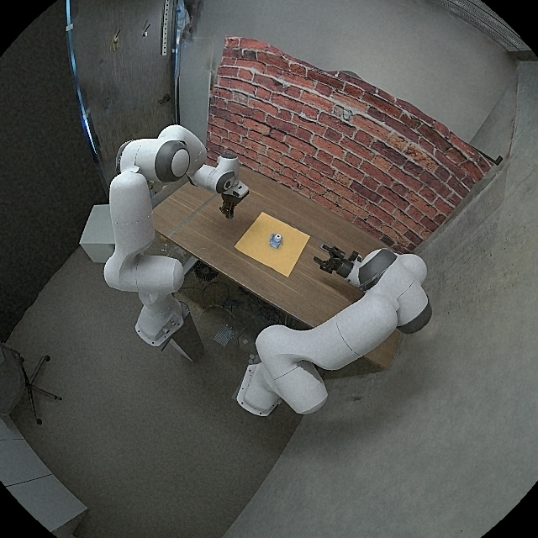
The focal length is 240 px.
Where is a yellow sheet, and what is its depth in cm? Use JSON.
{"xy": [282, 256], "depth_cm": 117.2}
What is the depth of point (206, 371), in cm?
159.9
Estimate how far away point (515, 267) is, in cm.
47.2
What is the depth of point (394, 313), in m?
0.416
